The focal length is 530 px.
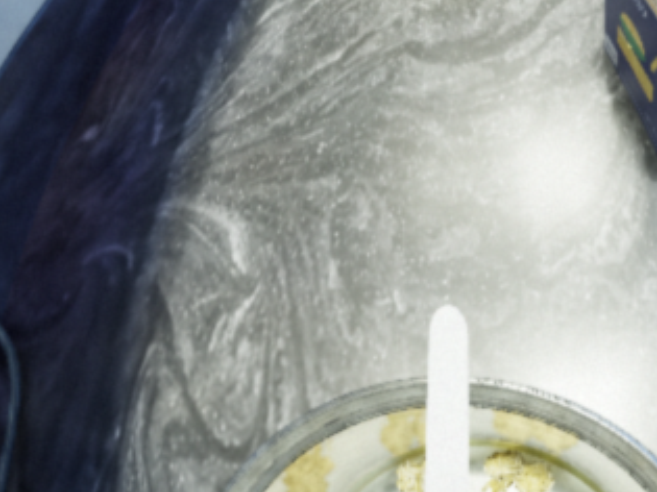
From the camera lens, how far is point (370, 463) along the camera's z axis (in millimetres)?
218

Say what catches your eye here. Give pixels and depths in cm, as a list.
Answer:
- power cord (7, 468): 33.1 cm

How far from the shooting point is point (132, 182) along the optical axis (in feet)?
1.392

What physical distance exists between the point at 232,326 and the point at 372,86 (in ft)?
0.635

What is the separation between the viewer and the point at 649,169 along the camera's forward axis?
0.264 m

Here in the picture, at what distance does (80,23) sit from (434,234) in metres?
0.470

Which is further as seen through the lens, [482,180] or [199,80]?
[199,80]

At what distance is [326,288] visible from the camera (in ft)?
1.005

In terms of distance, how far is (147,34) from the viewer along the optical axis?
550 millimetres

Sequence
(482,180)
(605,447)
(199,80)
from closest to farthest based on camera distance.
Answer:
(605,447), (482,180), (199,80)

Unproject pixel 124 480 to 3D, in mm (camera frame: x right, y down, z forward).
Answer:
(-136, 143, 299)

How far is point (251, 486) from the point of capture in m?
0.170

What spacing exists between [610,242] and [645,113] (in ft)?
0.290

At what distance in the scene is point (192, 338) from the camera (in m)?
0.326

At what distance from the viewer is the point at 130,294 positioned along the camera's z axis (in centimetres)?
36.5

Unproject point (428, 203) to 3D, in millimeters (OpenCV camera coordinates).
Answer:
(59, -25, 308)

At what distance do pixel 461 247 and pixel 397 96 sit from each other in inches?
5.14
